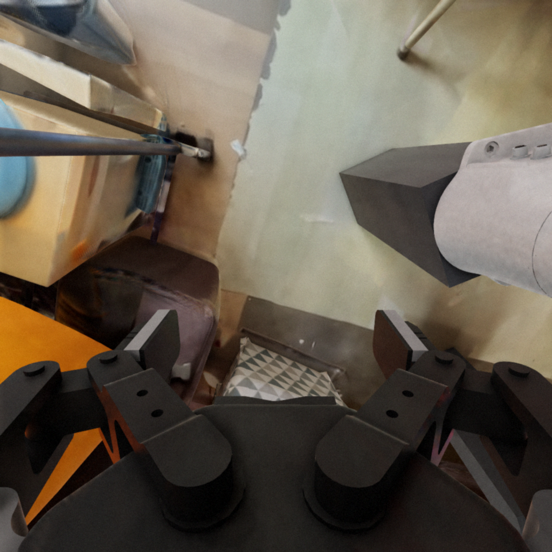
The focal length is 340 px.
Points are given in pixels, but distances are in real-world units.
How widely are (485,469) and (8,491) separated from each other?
0.85 m

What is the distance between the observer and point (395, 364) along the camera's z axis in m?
0.12

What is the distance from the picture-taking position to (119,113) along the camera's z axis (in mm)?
510

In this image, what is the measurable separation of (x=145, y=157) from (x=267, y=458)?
0.75m

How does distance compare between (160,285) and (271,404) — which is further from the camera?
(160,285)

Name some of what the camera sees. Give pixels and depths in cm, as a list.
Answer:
- teal ribbed slab (152, 181): 73.1 cm
- clothes rack (77, 143): 33.4 cm

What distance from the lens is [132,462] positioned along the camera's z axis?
0.222 feet

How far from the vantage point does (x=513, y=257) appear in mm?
307

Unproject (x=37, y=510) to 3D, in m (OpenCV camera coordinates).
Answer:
(-0.194, 0.191, 0.276)

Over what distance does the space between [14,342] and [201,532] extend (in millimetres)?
377

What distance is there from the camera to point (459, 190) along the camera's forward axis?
15.05 inches

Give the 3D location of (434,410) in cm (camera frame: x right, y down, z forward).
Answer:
(3.5, 3.0, 7.6)

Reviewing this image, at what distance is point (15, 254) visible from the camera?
452 millimetres

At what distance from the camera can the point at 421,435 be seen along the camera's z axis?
0.07 metres

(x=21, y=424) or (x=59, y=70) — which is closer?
(x=21, y=424)

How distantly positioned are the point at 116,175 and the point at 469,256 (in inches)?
21.55

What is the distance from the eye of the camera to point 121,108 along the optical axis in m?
0.51

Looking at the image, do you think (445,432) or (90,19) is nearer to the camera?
(445,432)
